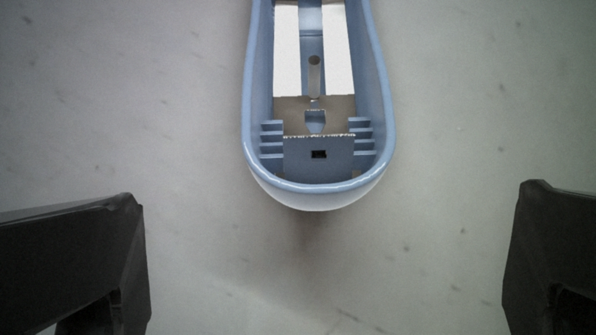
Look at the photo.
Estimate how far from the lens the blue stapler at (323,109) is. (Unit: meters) Depth: 0.136 m.
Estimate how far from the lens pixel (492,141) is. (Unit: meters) Depth: 0.157 m.
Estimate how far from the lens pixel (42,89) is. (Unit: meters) Depth: 0.158 m.
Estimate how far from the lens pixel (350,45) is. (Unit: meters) Depth: 0.148 m.
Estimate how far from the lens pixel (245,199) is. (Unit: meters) Depth: 0.156 m.
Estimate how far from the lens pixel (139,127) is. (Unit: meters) Depth: 0.157 m.
